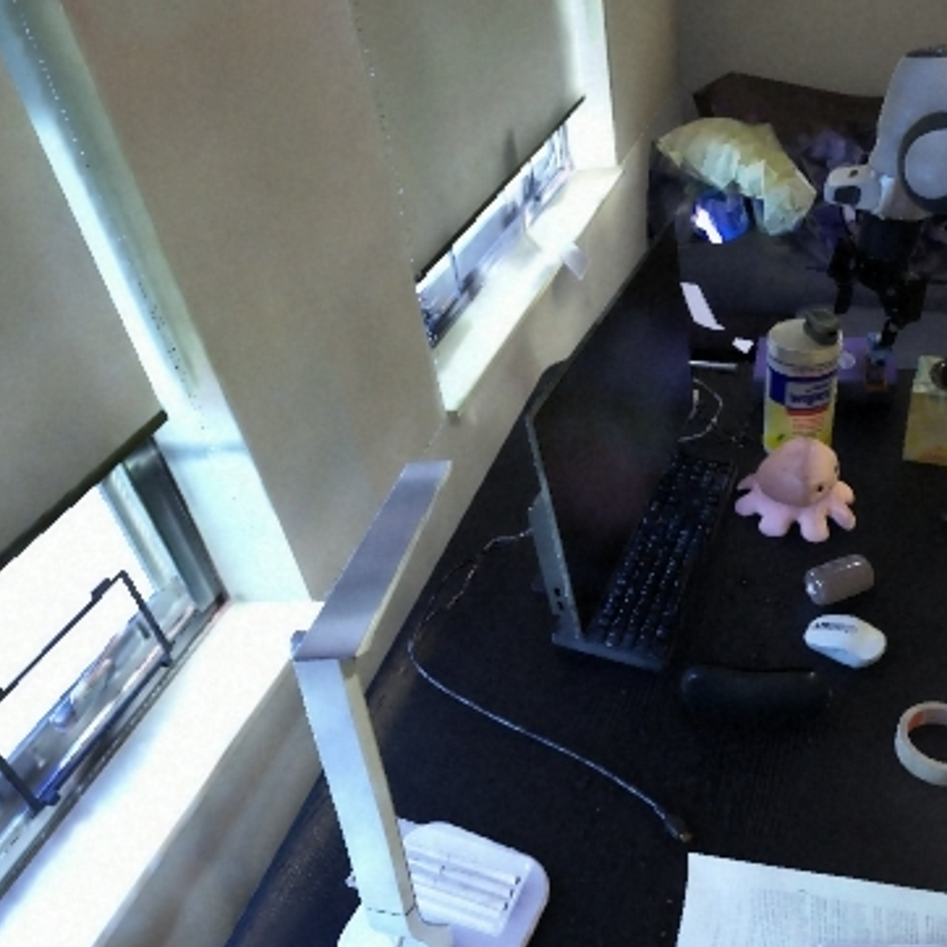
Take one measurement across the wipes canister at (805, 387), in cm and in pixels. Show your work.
True span ≈ 10.5 cm
Edge pixels: (767, 386), (836, 389)
Span in pixels = √((836 - 767)² + (389 - 386)²) = 69 px
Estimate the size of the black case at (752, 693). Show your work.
True span ≈ 16.1 cm
Edge pixels: (683, 689), (828, 698)
Span in pixels = √((828 - 683)² + (698 - 689)²) = 145 px
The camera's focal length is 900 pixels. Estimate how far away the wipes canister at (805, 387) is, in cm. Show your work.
Depth = focal length × true span / span in pixels = 900 × 10.5 / 69 = 137.0 cm
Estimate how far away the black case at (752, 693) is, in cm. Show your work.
Depth = focal length × true span / span in pixels = 900 × 16.1 / 145 = 99.9 cm
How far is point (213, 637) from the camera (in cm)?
121.2
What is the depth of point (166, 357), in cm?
101.4
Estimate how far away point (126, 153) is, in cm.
87.1
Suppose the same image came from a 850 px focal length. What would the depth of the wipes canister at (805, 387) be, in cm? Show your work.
Depth = focal length × true span / span in pixels = 850 × 10.5 / 69 = 129.3 cm
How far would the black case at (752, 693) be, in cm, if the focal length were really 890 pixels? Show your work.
Depth = focal length × true span / span in pixels = 890 × 16.1 / 145 = 98.8 cm
